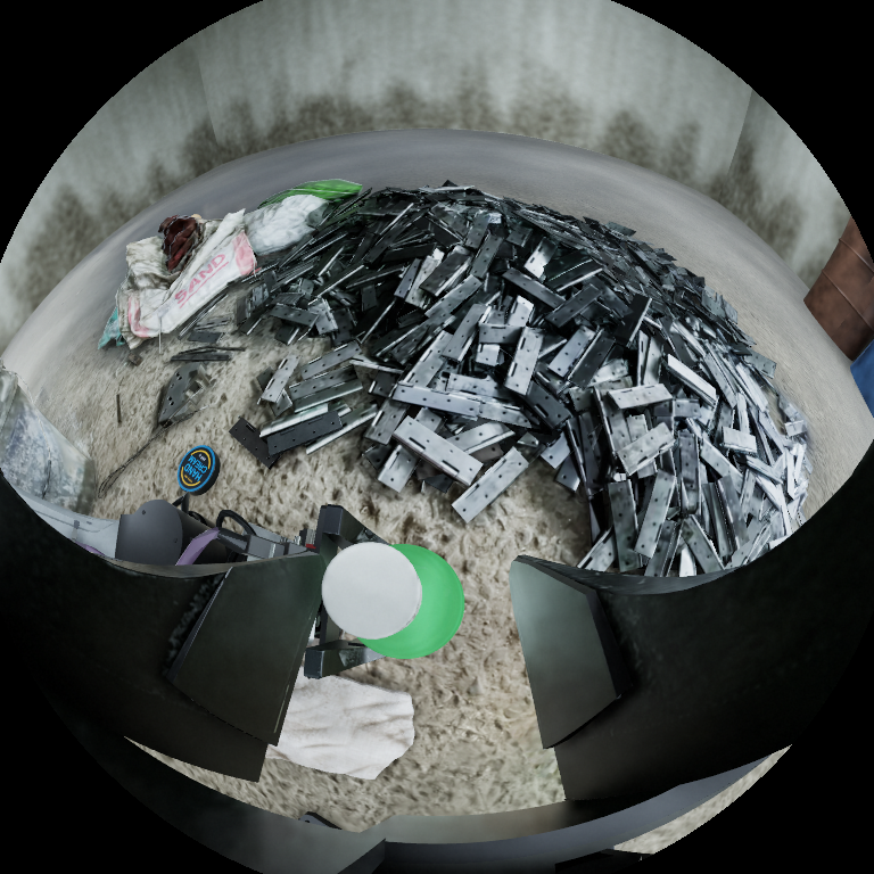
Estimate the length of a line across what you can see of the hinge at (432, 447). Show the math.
True span ≈ 12.0 cm
Edges: (399, 426), (475, 475)
Apparent span = √((475 - 399)² + (475 - 426)²) = 90 px
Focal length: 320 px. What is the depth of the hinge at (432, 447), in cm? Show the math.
Distance = focal length · true span / apparent span = 320 · 12.0 / 90 = 42.7 cm
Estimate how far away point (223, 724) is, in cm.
3.8
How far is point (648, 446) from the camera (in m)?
0.398
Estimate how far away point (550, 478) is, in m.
0.444
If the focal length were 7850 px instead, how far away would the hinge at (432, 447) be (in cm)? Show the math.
Distance = focal length · true span / apparent span = 7850 · 12.0 / 90 = 1046.7 cm
